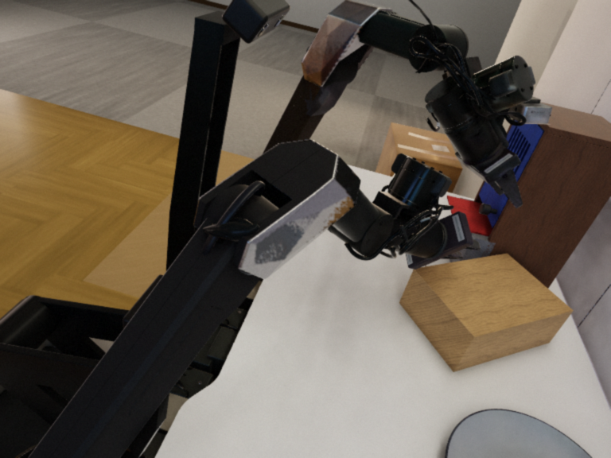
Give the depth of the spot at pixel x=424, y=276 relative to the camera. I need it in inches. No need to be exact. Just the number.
28
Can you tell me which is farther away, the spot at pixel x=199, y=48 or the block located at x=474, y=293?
block located at x=474, y=293
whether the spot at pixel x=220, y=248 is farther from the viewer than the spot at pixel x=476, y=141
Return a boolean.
false
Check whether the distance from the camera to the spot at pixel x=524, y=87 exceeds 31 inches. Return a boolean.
false
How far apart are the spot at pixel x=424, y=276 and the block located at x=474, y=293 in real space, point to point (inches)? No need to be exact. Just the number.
3
